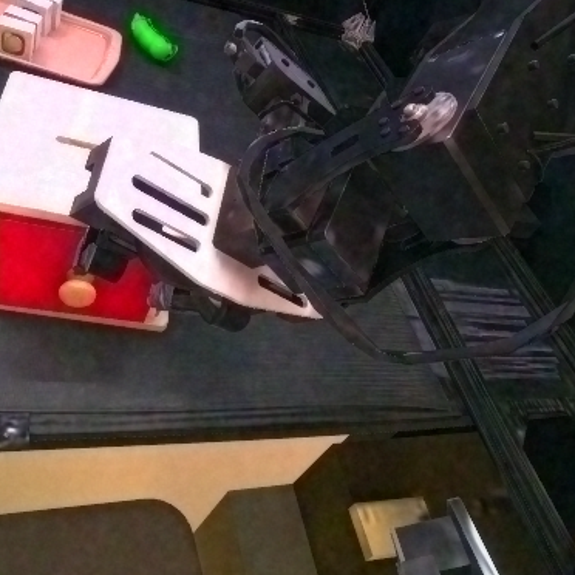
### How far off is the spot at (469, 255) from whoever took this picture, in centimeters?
71.4

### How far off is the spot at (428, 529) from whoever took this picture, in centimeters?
18.6

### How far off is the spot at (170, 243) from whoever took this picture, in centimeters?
24.7

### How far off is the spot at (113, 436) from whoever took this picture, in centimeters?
38.9

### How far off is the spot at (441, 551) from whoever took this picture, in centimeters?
18.0

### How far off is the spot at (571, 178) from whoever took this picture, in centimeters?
74.9

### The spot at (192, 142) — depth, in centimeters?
44.5

